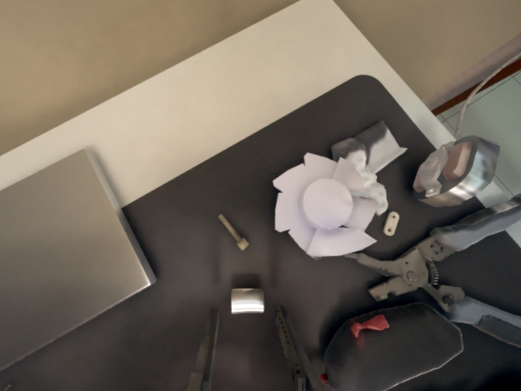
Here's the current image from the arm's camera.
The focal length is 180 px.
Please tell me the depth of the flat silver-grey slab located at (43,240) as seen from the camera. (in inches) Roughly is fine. From the lens, the flat silver-grey slab located at (43,240) is about 6 in away.
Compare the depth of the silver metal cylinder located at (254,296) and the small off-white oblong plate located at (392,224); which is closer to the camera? Between the small off-white oblong plate located at (392,224) and the silver metal cylinder located at (254,296), the nearer to the camera turns out to be the silver metal cylinder.
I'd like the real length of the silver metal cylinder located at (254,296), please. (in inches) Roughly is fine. In the real world, the longest dimension of the silver metal cylinder located at (254,296) is about 1 in.
